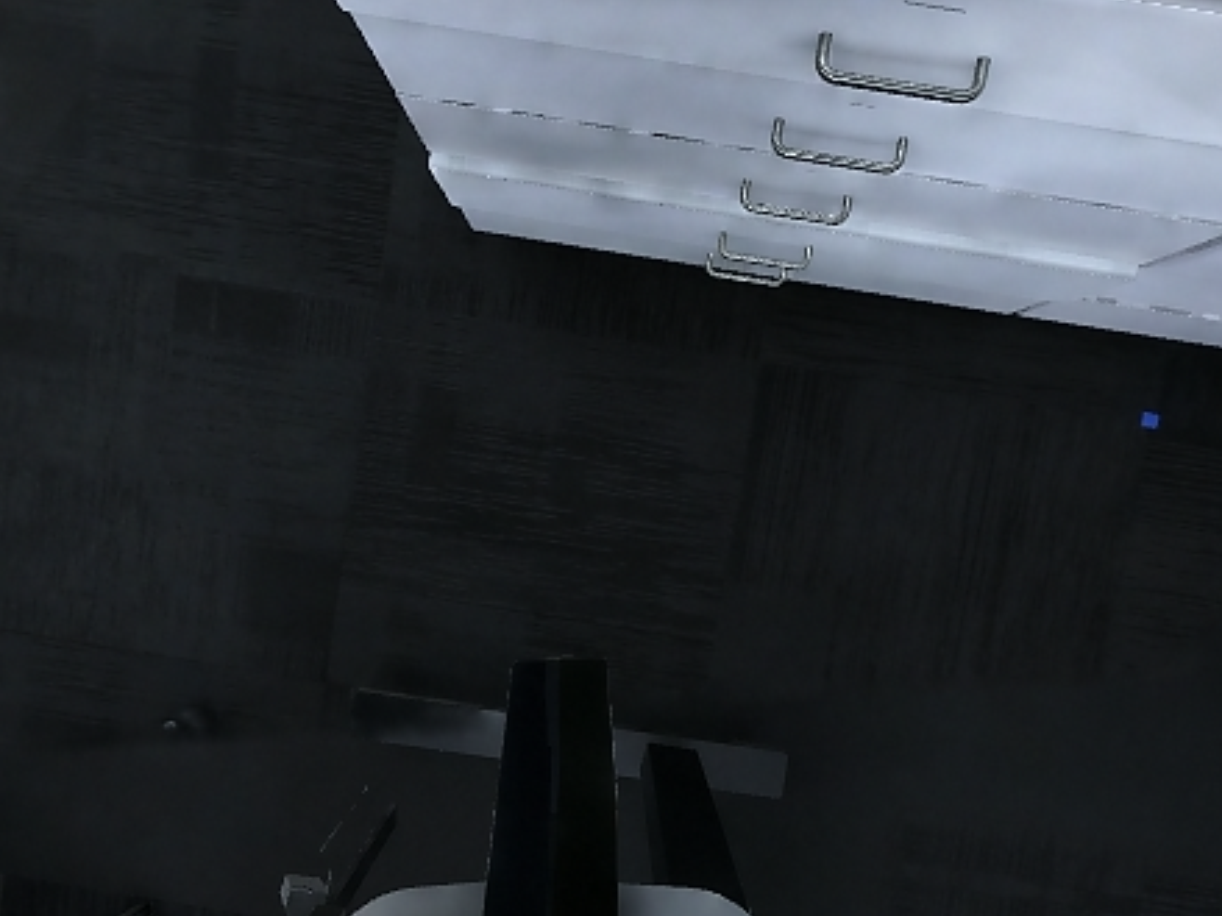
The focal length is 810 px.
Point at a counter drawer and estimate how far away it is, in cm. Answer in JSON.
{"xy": [716, 212], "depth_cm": 86.9}
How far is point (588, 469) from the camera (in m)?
1.274
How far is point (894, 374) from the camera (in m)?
1.257
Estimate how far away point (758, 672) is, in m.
1.290
